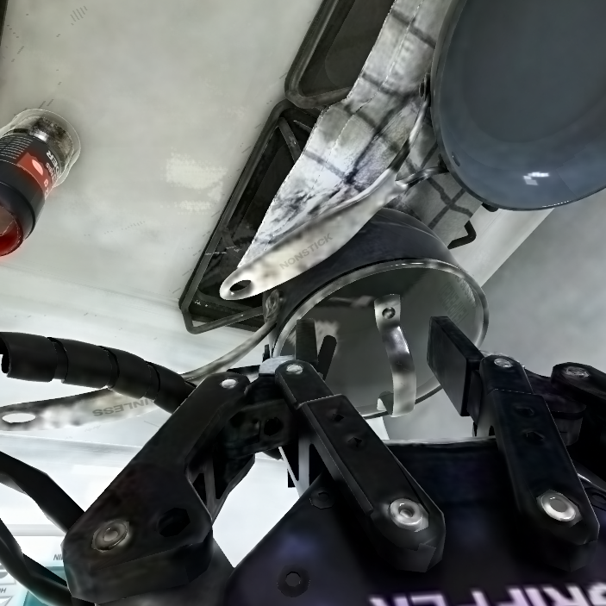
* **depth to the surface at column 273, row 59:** 27 cm
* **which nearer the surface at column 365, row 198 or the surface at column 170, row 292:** the surface at column 365, row 198
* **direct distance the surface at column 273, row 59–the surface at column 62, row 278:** 25 cm
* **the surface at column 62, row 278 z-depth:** 36 cm
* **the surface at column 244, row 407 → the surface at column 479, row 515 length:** 6 cm
